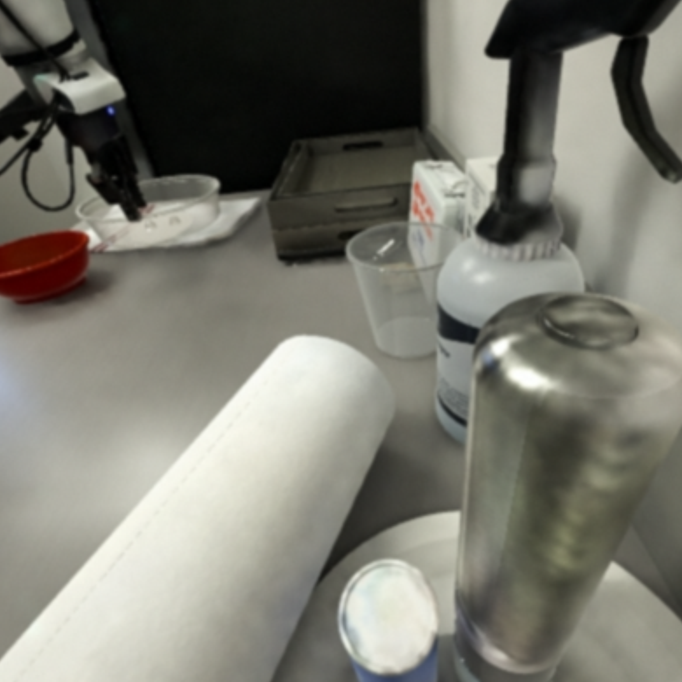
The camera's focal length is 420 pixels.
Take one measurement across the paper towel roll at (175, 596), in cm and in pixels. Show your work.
Physical span ≈ 9.9 cm
Endpoints: (108, 537), (270, 681)
Span in pixels = √((270 − 108)² + (681 − 537)²) = 217 px
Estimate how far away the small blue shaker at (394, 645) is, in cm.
16.0
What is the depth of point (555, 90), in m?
0.215
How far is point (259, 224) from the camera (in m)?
0.805
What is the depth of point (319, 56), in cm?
90.1
